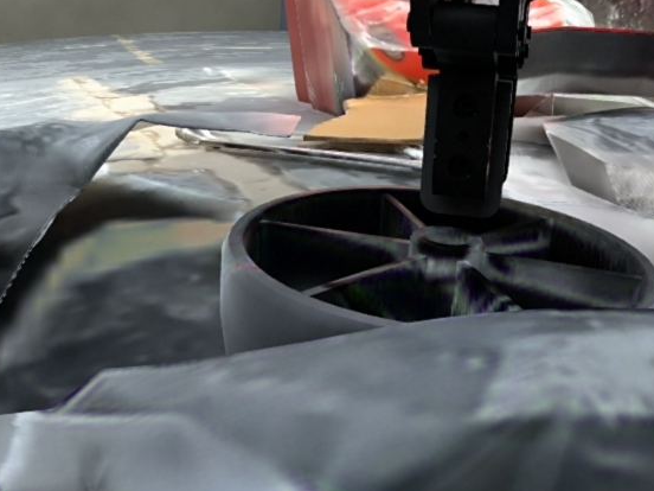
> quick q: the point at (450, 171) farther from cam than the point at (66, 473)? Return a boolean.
True
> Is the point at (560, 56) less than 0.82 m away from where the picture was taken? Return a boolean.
True
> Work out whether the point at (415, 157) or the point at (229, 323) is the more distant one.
point at (415, 157)
